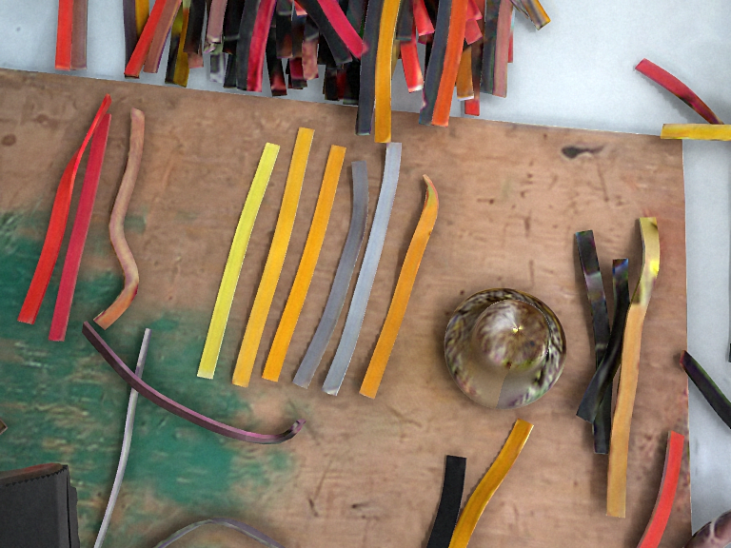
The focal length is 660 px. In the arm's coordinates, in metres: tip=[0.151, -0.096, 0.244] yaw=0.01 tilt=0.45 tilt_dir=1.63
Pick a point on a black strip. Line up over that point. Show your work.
Black strip: at (595, 399)
Where the gripper would land: (394, 474)
Error right in the picture ≈ 0.101 m
Error up in the picture ≈ 0.037 m
Picture right, in the arm's axes = (cos(yaw), sin(yaw)) = (cos(0.01), sin(0.01)) = (1.000, 0.010)
Picture up, in the arm's axes = (-sin(yaw), cos(yaw)) = (-0.010, 1.000)
Move = error right × picture right + error up × picture up = 0.101 × (1.000, 0.010) + 0.037 × (-0.010, 1.000) = (0.101, 0.038) m
Goal = tip + move = (0.151, -0.096) + (0.101, 0.038) = (0.252, -0.058) m
Distance to move = √(0.101² + 0.038²) = 0.108 m
Already lined up (within 0.02 m)? 0.108 ≥ 0.02, so no
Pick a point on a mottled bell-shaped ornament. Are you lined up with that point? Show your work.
Mottled bell-shaped ornament: at (519, 344)
Where the gripper would land: (394, 474)
Error right in the picture ≈ 0.058 m
Error up in the picture ≈ 0.059 m
Picture right, in the arm's axes = (cos(yaw), sin(yaw)) = (cos(0.01), sin(0.01)) = (1.000, 0.010)
Picture up, in the arm's axes = (-sin(yaw), cos(yaw)) = (-0.010, 1.000)
Move = error right × picture right + error up × picture up = 0.058 × (1.000, 0.010) + 0.059 × (-0.010, 1.000) = (0.057, 0.060) m
Goal = tip + move = (0.151, -0.096) + (0.057, 0.060) = (0.208, -0.036) m
Distance to move = √(0.057² + 0.060²) = 0.083 m
Lined up (within 0.02 m)? 0.083 ≥ 0.02, so no
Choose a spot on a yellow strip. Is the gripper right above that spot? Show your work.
Yellow strip: at (212, 350)
Where the gripper would land: (394, 474)
Error right in the picture ≈ -0.097 m
Error up in the picture ≈ 0.064 m
Picture right, in the arm's axes = (cos(yaw), sin(yaw)) = (cos(0.01), sin(0.01)) = (1.000, 0.010)
Picture up, in the arm's axes = (-sin(yaw), cos(yaw)) = (-0.010, 1.000)
Move = error right × picture right + error up × picture up = -0.097 × (1.000, 0.010) + 0.064 × (-0.010, 1.000) = (-0.098, 0.063) m
Goal = tip + move = (0.151, -0.096) + (-0.098, 0.063) = (0.053, -0.033) m
Distance to move = √((-0.098)² + 0.063²) = 0.117 m
Lined up (within 0.02 m)? 0.117 ≥ 0.02, so no
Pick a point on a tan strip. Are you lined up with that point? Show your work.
Tan strip: at (645, 286)
Where the gripper would land: (394, 474)
Error right in the picture ≈ 0.132 m
Error up in the picture ≈ 0.096 m
Picture right, in the arm's axes = (cos(yaw), sin(yaw)) = (cos(0.01), sin(0.01)) = (1.000, 0.010)
Picture up, in the arm's axes = (-sin(yaw), cos(yaw)) = (-0.010, 1.000)
Move = error right × picture right + error up × picture up = 0.132 × (1.000, 0.010) + 0.096 × (-0.010, 1.000) = (0.131, 0.097) m
Goal = tip + move = (0.151, -0.096) + (0.131, 0.097) = (0.282, 0.001) m
Distance to move = √(0.131² + 0.097²) = 0.163 m
Lined up (within 0.02 m)? 0.163 ≥ 0.02, so no
